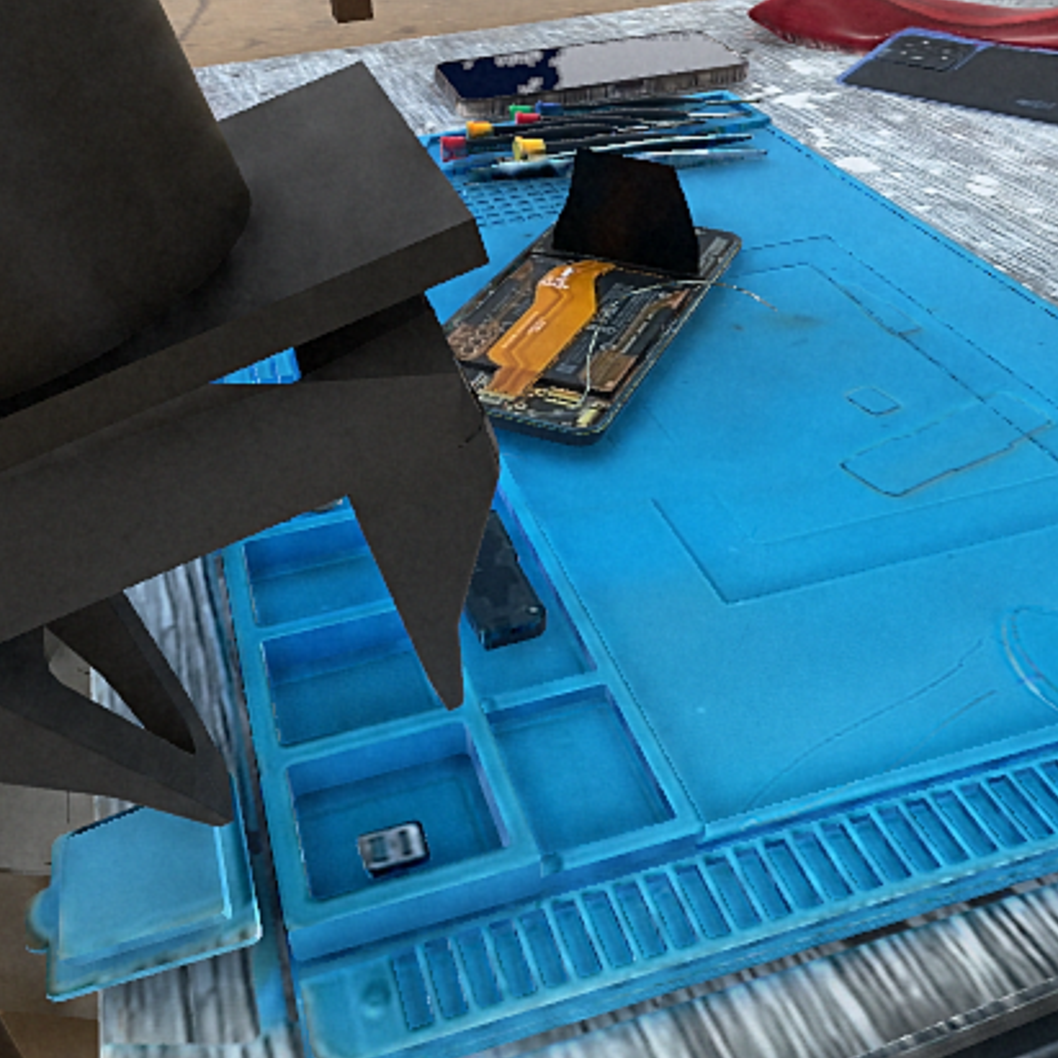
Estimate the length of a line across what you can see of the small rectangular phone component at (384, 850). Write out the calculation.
Physical size ≈ 1.4 cm
Edge pixels: (360, 858), (426, 839)
Apparent size = √((426 - 360)² + (858 - 839)²) = 69 px
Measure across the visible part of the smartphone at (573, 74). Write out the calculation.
Physical size ≈ 17.5 cm
Edge pixels: (443, 92), (738, 53)
Apparent size = √((738 - 443)² + (92 - 53)²) = 298 px
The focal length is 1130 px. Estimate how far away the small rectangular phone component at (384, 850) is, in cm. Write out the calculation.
Distance from the camera = focal length × physical size / apparent size = 1130 × 1.4 / 69 = 22.9 cm
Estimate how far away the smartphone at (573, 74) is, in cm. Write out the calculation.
Distance from the camera = focal length × physical size / apparent size = 1130 × 17.5 / 298 = 66.4 cm
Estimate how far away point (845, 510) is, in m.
0.323
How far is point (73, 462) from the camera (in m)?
0.129
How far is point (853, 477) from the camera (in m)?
0.335
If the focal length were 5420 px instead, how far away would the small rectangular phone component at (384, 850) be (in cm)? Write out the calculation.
Distance from the camera = focal length × physical size / apparent size = 5420 × 1.4 / 69 = 110.0 cm
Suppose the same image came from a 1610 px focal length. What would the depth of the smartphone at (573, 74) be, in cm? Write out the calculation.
Distance from the camera = focal length × physical size / apparent size = 1610 × 17.5 / 298 = 94.5 cm
